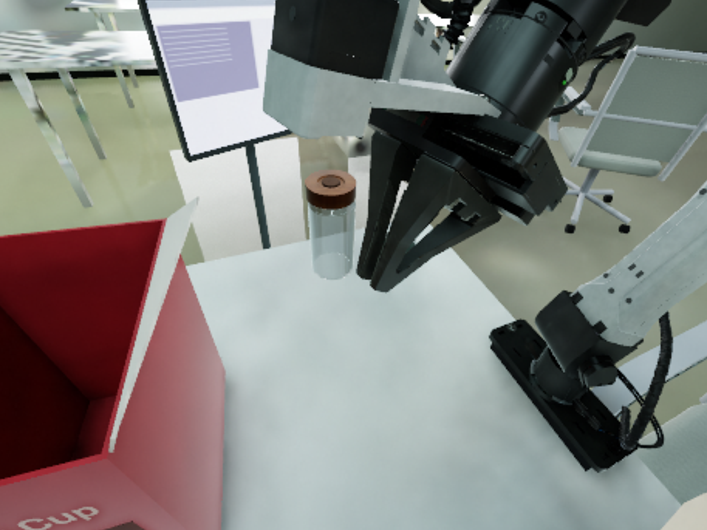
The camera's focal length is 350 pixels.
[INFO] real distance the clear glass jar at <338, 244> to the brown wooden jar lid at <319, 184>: 10.2 centimeters
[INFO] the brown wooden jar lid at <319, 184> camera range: 53.0 centimeters
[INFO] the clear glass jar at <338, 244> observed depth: 56.9 centimeters
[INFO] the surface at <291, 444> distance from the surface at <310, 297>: 22.7 centimeters
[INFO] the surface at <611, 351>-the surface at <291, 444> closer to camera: the surface at <611, 351>
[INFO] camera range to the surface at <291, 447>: 43.5 centimeters
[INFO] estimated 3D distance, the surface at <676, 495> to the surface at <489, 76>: 91.2 centimeters
